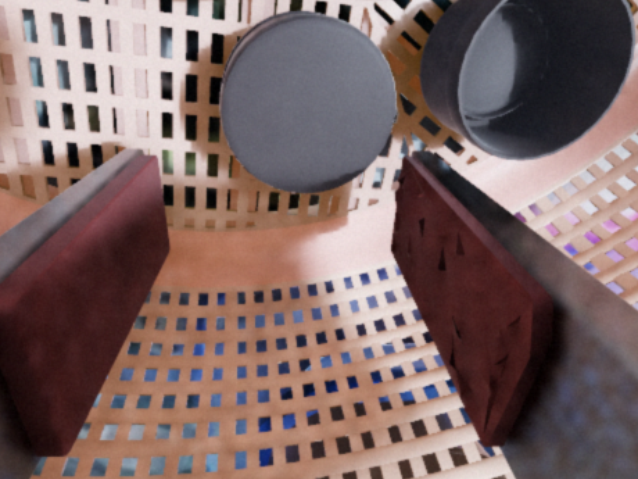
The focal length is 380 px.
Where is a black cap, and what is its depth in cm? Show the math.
Pixel: (322, 68)
Opposite edges: (307, 11), (307, 192)
Apparent size = 192 - 11 = 181 px
Physical size ≈ 3.1 cm
Distance from the camera = focal length · physical size / apparent size = 380 · 3.1 / 181 = 6.5 cm
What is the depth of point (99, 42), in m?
0.077
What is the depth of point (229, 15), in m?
0.078
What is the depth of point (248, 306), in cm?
9.8
